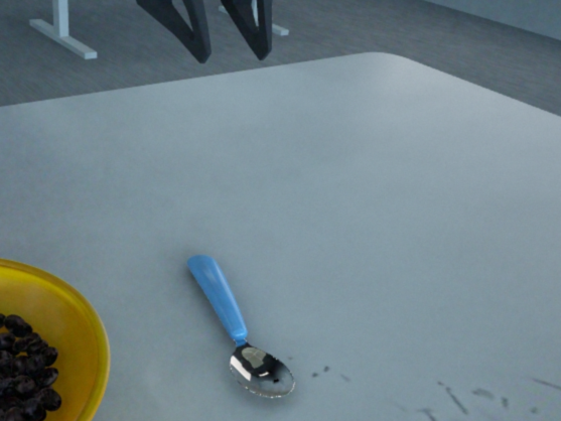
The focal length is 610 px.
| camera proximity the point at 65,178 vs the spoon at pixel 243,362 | the spoon at pixel 243,362 |
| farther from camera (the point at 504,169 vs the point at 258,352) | the point at 504,169 |
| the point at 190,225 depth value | 44cm |
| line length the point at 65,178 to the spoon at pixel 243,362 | 24cm |
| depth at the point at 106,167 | 50cm |
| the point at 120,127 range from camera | 57cm |
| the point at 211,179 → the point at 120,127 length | 13cm |
